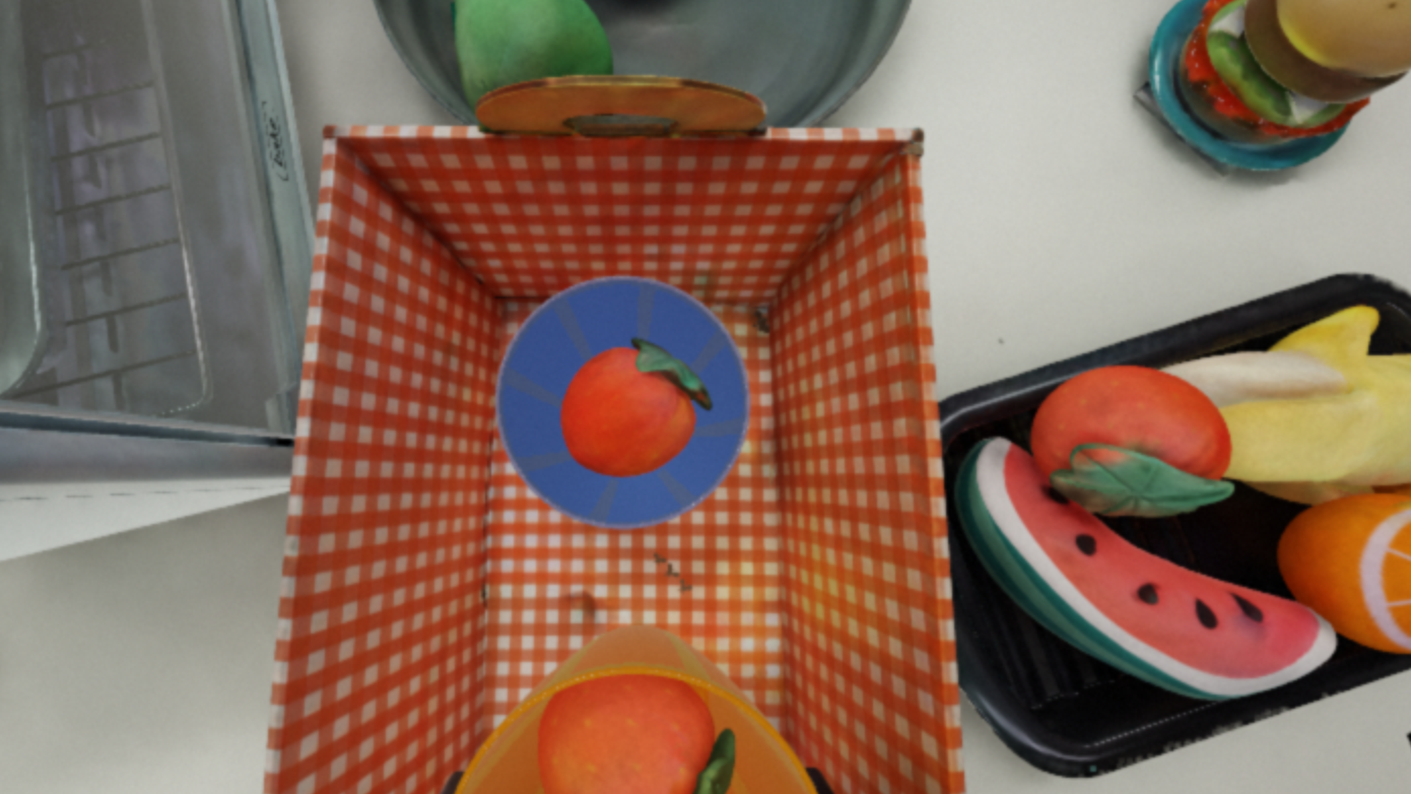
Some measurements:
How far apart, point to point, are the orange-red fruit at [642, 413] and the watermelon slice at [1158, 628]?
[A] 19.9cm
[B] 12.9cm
A

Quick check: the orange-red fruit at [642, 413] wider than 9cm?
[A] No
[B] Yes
A

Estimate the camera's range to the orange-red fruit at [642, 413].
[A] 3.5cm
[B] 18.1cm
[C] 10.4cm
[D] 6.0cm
B

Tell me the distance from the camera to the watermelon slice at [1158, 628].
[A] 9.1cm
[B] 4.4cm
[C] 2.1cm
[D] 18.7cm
D

